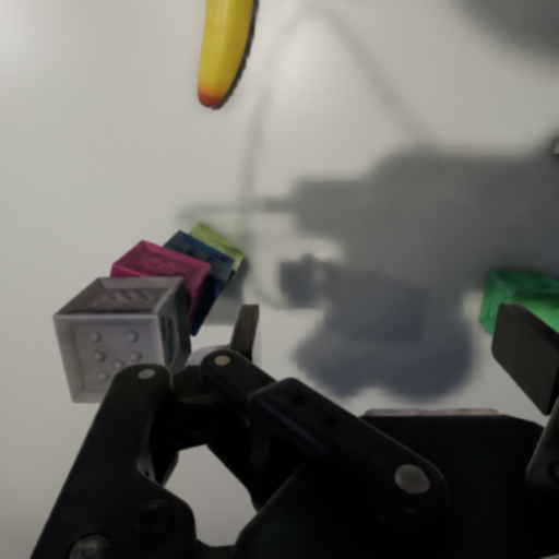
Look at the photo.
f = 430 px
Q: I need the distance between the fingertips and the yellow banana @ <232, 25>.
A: I'd put it at 26.7 centimeters.
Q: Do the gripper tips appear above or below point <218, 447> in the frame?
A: In the frame, the gripper tips are above point <218, 447>.
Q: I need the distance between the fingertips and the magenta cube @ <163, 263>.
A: I'd put it at 17.2 centimeters.
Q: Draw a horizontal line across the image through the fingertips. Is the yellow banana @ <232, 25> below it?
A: No.
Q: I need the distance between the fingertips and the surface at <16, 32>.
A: I'd put it at 39.1 centimeters.
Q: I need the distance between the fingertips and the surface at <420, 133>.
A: I'd put it at 26.7 centimeters.
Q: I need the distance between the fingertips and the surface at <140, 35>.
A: I'd put it at 32.7 centimeters.
